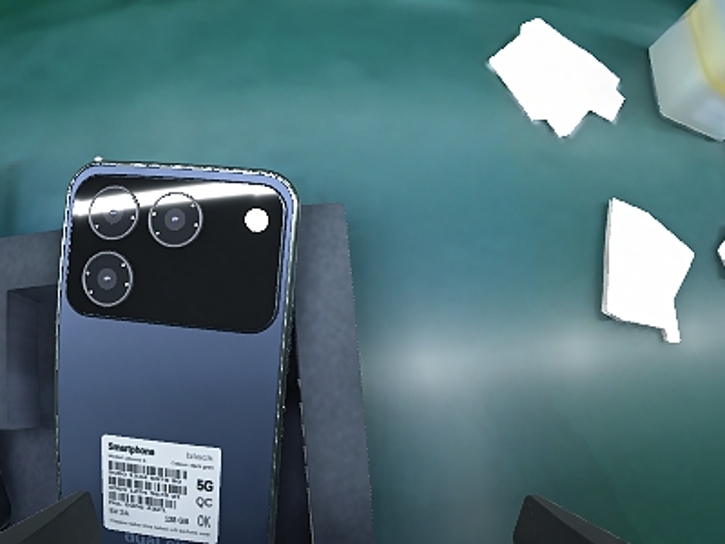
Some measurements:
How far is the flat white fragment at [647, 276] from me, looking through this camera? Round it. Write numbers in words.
twenty-one centimetres
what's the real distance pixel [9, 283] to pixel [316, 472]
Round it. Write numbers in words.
twelve centimetres
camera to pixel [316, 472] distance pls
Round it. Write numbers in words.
fifteen centimetres
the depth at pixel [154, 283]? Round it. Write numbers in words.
fifteen centimetres
